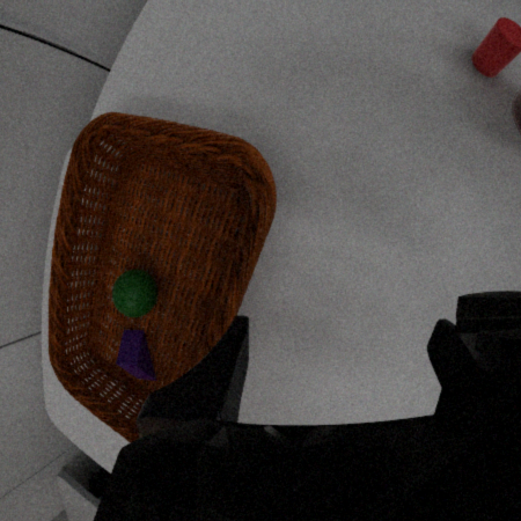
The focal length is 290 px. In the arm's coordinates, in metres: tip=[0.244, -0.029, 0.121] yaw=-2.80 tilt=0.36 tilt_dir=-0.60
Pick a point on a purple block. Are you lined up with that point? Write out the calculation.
Purple block: at (137, 349)
Spot straight below the gripper: (345, 291)
Error right in the image ≈ -0.188 m
Error up in the image ≈ -0.072 m
Image right, in the arm's axes = (cos(yaw), sin(yaw)) = (cos(-2.80), sin(-2.80)) = (-0.942, -0.335)
Image up, in the arm's axes = (-sin(yaw), cos(yaw)) = (0.335, -0.942)
Move = error right × image right + error up × image up = -0.188 × (-0.942, -0.335) + (-0.072) × (0.335, -0.942) = (0.153, 0.131) m
Target = tip + move = (0.244, -0.029) + (0.153, 0.131) = (0.397, 0.102) m
Length of the move = √(0.153² + 0.131²) = 0.201 m
Lined up (within 0.02 m)? 0.201 ≥ 0.02, so no
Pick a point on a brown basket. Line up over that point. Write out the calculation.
Brown basket: at (212, 164)
Spot straight below the gripper: (345, 291)
Error right in the image ≈ -0.099 m
Error up in the image ≈ 0.092 m
Image right, in the arm's axes = (cos(yaw), sin(yaw)) = (cos(-2.80), sin(-2.80)) = (-0.942, -0.335)
Image up, in the arm's axes = (-sin(yaw), cos(yaw)) = (0.335, -0.942)
Move = error right × image right + error up × image up = -0.099 × (-0.942, -0.335) + 0.092 × (0.335, -0.942) = (0.124, -0.053) m
Target = tip + move = (0.244, -0.029) + (0.124, -0.053) = (0.368, -0.082) m
Length of the move = √(0.124² + (-0.053)²) = 0.135 m
Lined up already (within 0.02 m)? 0.135 ≥ 0.02, so no
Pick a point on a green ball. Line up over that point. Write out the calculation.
Green ball: at (131, 294)
Spot straight below the gripper: (345, 291)
Error right in the image ≈ -0.167 m
Error up in the image ≈ -0.007 m
Image right, in the arm's axes = (cos(yaw), sin(yaw)) = (cos(-2.80), sin(-2.80)) = (-0.942, -0.335)
Image up, in the arm's axes = (-sin(yaw), cos(yaw)) = (0.335, -0.942)
Move = error right × image right + error up × image up = -0.167 × (-0.942, -0.335) + (-0.007) × (0.335, -0.942) = (0.155, 0.063) m
Target = tip + move = (0.244, -0.029) + (0.155, 0.063) = (0.399, 0.034) m
Length of the move = √(0.155² + 0.063²) = 0.167 m
Lined up already (within 0.02 m)? 0.167 ≥ 0.02, so no
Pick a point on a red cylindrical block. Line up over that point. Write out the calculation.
Red cylindrical block: at (488, 63)
Spot straight below the gripper: (345, 291)
Error right in the image ≈ 0.119 m
Error up in the image ≈ 0.198 m
Image right, in the arm's axes = (cos(yaw), sin(yaw)) = (cos(-2.80), sin(-2.80)) = (-0.942, -0.335)
Image up, in the arm's axes = (-sin(yaw), cos(yaw)) = (0.335, -0.942)
Move = error right × image right + error up × image up = 0.119 × (-0.942, -0.335) + 0.198 × (0.335, -0.942) = (-0.046, -0.226) m
Target = tip + move = (0.244, -0.029) + (-0.046, -0.226) = (0.198, -0.255) m
Length of the move = √((-0.046)² + (-0.226)²) = 0.231 m
Lined up already (within 0.02 m)? 0.231 ≥ 0.02, so no
